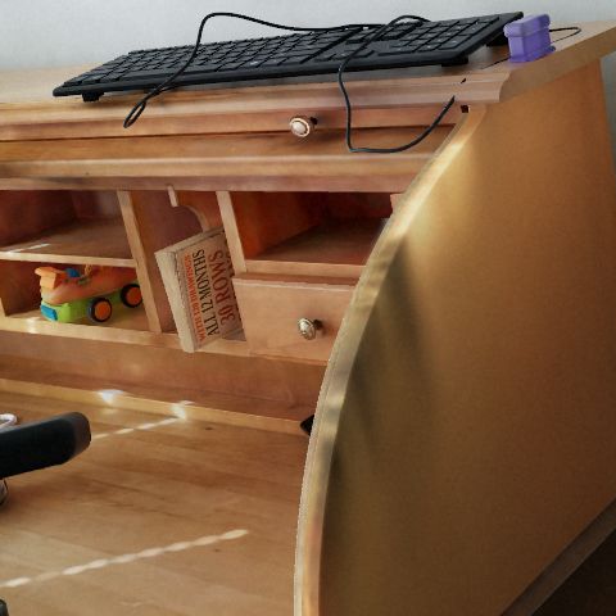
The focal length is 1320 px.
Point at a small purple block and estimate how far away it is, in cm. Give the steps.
Position in the image: (525, 44)
Edge pixels: (525, 16), (532, 60)
Span in the image = sqrt((532 - 525)^2 + (60 - 16)^2) = 45 px
Physical span ≈ 3.5 cm
Depth = focal length * physical span / span in the image = 1320 * 3.5 / 45 = 102.7 cm
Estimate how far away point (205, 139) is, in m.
1.20
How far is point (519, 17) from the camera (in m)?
1.13
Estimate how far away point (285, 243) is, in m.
1.31
